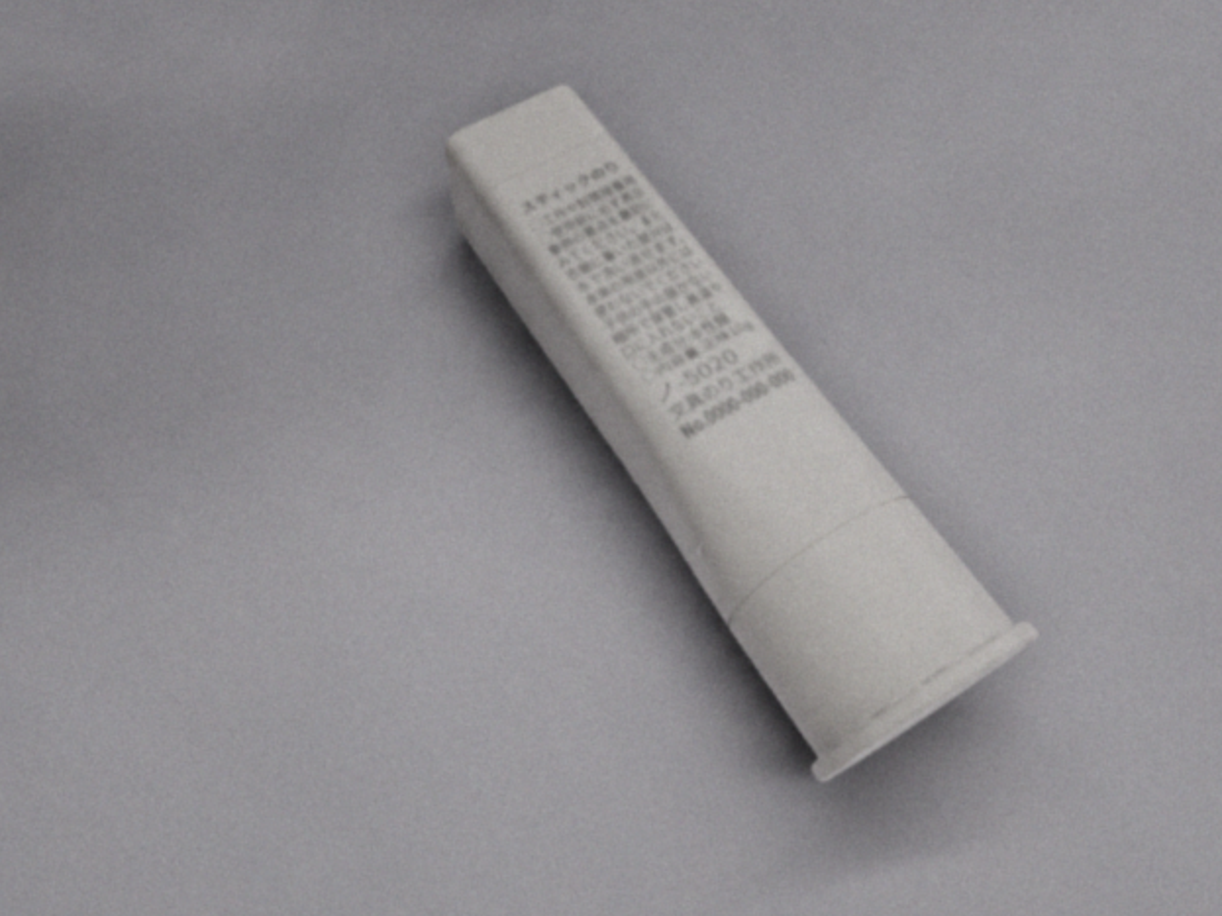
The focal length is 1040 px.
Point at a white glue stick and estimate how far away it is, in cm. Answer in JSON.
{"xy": [687, 363], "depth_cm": 11.5}
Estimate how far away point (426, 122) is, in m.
0.158
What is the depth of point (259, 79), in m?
0.162
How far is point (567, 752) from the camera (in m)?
0.118
